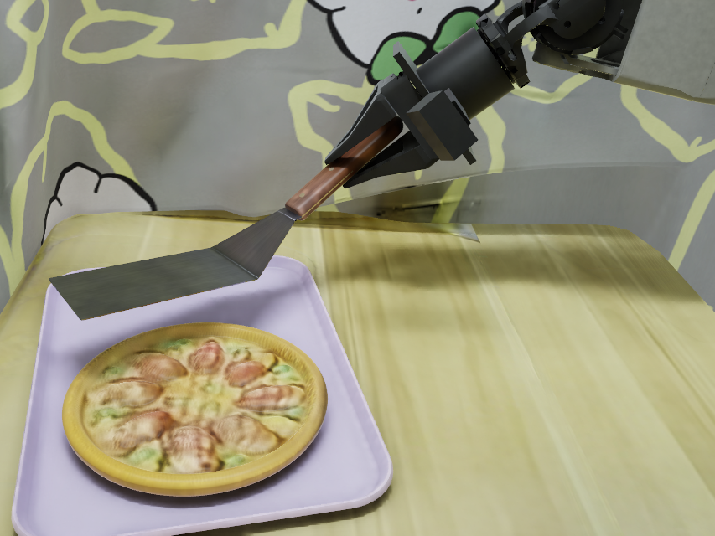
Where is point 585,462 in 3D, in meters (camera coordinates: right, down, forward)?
(0.146, 0.125, 0.505)

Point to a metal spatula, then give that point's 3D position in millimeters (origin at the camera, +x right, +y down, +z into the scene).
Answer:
(232, 258), at (-97, -7, 601)

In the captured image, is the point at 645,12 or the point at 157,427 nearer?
the point at 157,427

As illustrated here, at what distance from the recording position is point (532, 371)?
58.9cm

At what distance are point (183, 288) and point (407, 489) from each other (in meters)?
0.21

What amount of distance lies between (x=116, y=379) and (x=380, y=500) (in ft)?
0.65

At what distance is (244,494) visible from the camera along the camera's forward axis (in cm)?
45.8

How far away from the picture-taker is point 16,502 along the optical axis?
42.8 centimetres

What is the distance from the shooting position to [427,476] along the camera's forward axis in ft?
1.59

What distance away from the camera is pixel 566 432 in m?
0.53

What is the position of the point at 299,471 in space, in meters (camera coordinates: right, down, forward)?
(-0.035, 0.125, 0.477)

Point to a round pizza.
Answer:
(212, 404)

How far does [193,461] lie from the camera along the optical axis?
1.496 feet

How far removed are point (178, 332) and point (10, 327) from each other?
14.0 centimetres

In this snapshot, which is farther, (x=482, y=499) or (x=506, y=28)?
(x=506, y=28)

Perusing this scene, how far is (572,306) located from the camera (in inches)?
26.63

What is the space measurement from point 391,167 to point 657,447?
279 mm

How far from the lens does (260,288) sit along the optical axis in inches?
26.29

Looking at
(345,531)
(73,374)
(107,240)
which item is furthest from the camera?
(107,240)
